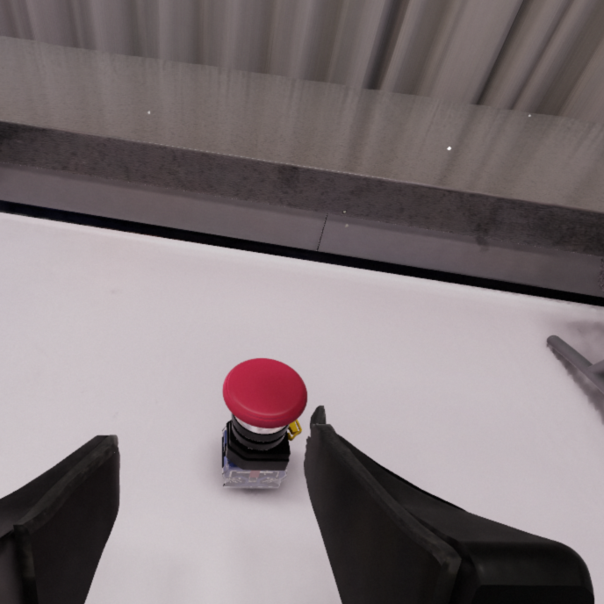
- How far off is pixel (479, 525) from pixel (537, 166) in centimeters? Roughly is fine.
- 52 cm
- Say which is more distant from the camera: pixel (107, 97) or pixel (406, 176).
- pixel (107, 97)
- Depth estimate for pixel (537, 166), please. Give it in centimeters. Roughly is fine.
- 50 cm
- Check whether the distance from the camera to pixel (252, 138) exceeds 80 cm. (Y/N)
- N
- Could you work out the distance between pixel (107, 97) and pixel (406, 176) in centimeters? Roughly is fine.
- 37 cm
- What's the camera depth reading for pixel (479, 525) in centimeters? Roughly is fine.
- 6 cm
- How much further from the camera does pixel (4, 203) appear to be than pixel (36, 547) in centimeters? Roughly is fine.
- 33 cm
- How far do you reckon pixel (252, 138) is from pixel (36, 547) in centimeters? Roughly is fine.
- 41 cm
